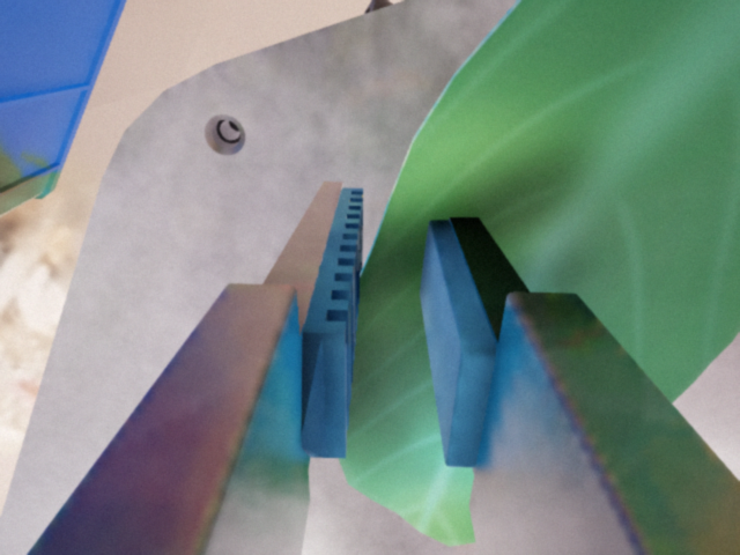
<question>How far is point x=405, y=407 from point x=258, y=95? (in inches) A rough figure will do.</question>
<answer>4 in</answer>
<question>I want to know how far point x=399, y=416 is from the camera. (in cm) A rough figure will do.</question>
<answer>10 cm</answer>
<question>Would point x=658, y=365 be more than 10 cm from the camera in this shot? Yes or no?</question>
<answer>no</answer>
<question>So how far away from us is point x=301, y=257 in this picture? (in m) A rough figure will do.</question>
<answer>0.05 m</answer>
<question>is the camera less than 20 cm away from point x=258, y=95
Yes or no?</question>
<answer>yes</answer>
